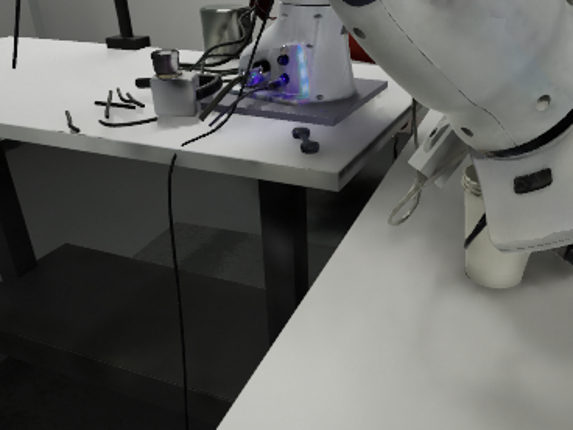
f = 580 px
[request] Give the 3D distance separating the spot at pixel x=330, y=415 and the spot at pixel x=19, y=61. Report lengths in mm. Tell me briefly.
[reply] Close to 1253 millimeters.
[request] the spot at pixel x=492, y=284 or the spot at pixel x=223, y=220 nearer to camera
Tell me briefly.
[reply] The nearer one is the spot at pixel x=492, y=284.
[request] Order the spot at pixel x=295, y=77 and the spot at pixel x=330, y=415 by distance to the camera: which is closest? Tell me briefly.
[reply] The spot at pixel x=330, y=415 is closest.
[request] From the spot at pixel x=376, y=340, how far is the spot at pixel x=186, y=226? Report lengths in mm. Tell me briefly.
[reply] 1892 millimeters or so.
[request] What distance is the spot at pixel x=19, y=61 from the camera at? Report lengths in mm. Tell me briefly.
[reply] 1363 millimeters.
